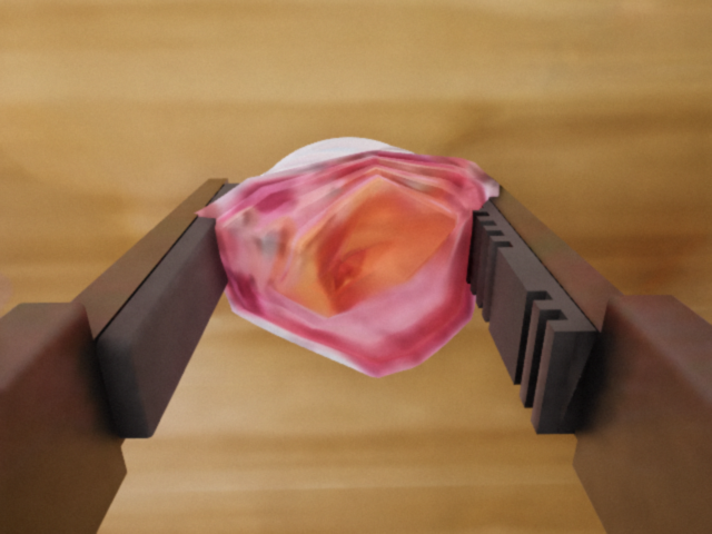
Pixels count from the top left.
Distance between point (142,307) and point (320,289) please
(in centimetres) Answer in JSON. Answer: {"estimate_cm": 2.6}
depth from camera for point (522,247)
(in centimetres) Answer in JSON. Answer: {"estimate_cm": 6.5}
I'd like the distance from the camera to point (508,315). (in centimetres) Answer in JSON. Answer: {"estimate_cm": 6.1}
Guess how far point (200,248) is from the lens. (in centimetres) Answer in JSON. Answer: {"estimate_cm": 6.8}
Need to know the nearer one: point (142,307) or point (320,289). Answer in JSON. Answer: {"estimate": "point (142,307)"}
